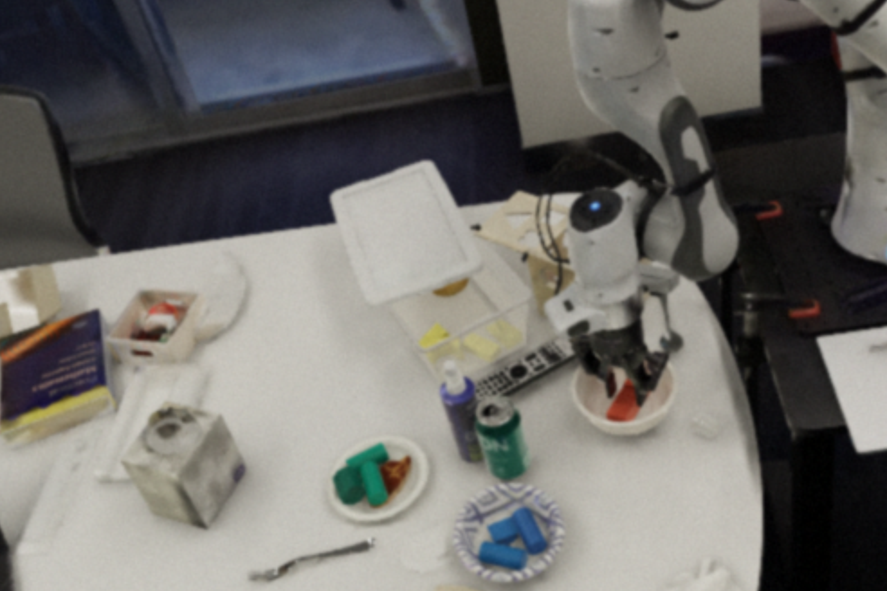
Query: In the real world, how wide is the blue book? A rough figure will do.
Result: About 0.2 meters across.
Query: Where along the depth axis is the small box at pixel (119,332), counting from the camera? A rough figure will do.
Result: Depth: 1.9 meters.
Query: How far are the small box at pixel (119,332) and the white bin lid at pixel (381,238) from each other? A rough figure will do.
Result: Just about 0.5 meters.
